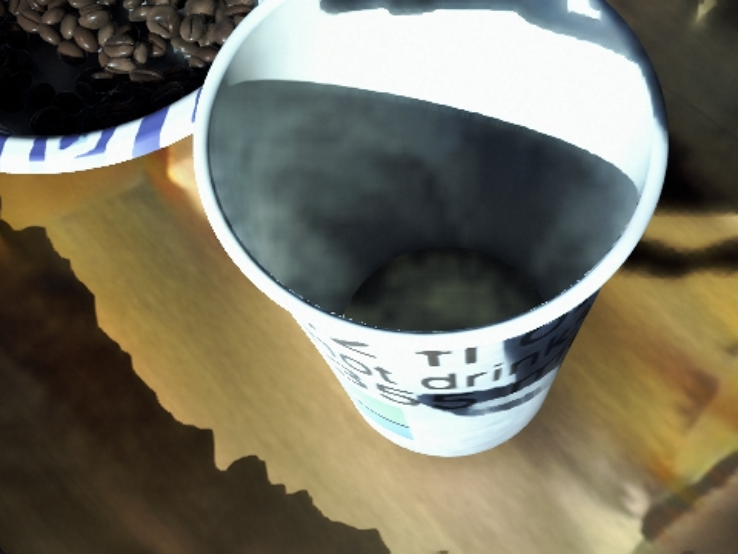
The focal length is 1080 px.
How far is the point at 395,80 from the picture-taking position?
24.8 centimetres

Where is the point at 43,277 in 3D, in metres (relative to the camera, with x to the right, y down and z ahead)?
(-0.096, 0.000, 0.324)

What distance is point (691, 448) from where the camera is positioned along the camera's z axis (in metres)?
0.28

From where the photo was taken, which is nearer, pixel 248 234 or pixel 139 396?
pixel 248 234

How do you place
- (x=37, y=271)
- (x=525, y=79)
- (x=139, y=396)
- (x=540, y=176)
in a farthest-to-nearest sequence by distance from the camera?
1. (x=37, y=271)
2. (x=139, y=396)
3. (x=540, y=176)
4. (x=525, y=79)

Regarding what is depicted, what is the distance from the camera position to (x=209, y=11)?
13.75 inches

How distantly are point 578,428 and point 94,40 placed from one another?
197 millimetres

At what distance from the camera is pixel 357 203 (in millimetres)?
279

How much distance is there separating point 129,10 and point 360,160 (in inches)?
5.42

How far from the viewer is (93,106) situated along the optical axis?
0.34 meters

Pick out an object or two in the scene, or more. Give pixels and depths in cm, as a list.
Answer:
- coffee bean (46, 28): 35.3 cm
- coffee cup (449, 243): 30.5 cm

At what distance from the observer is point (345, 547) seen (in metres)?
0.28

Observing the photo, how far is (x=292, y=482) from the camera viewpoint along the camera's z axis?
0.949ft

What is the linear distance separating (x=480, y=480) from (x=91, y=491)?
102 millimetres

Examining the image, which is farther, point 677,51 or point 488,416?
point 677,51

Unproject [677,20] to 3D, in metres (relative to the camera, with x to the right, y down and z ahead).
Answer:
(0.091, -0.076, 0.316)

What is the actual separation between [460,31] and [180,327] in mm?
127

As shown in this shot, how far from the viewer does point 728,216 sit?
1.014 ft
